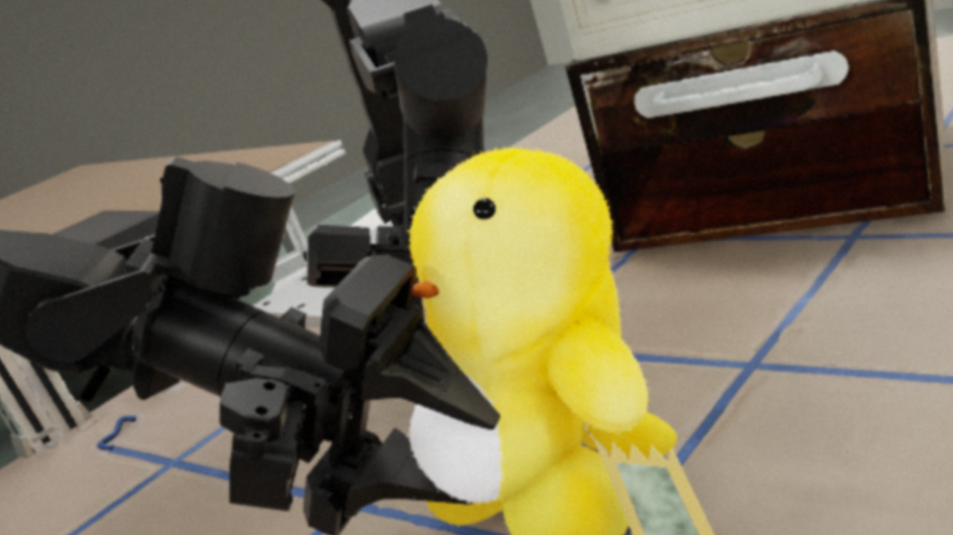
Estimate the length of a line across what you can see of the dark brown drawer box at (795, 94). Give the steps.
Real size ~ 35.3 cm
Edge pixels: (579, 121), (940, 76)
Apparent size = sqrt((940 - 579)**2 + (121 - 76)**2) = 364 px
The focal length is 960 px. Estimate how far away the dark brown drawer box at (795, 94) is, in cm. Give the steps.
Distance = focal length * real size / apparent size = 960 * 35.3 / 364 = 93.1 cm
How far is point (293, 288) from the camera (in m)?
1.187
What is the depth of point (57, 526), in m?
0.841
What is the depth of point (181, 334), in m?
0.543
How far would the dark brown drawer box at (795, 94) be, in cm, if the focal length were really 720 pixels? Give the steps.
Distance = focal length * real size / apparent size = 720 * 35.3 / 364 = 69.8 cm
